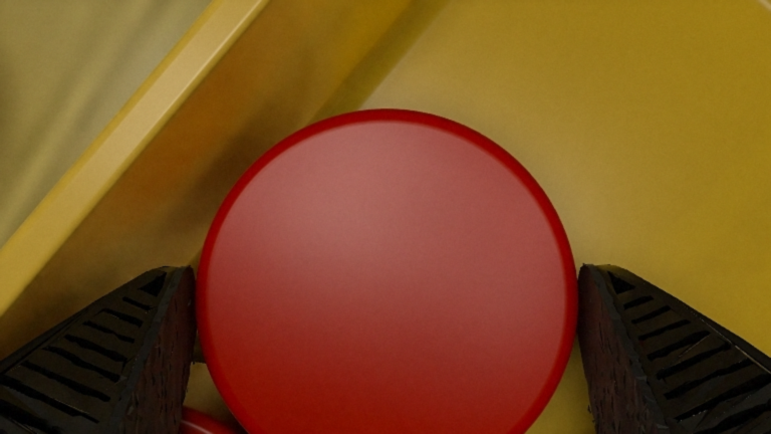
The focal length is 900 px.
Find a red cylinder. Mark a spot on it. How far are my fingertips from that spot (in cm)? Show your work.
Where the fingertips would meet: pixel (386, 263), depth ≈ 13.3 cm
Red cylinder: pixel (310, 301), depth ≈ 12.5 cm
Ahead = object depth - fingertip depth = 12.5 - 13.3 = -0.8 cm
Right of the fingertips ≈ -1.1 cm
Down from the fingertips ≈ 0.5 cm
Straight-line distance = √(ahead² + right² + down²) = √((-0.8)² + (-1.1)² + 0.5²) = 1.4 cm
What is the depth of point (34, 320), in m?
0.114
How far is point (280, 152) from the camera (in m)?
0.125
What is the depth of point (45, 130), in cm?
16.5
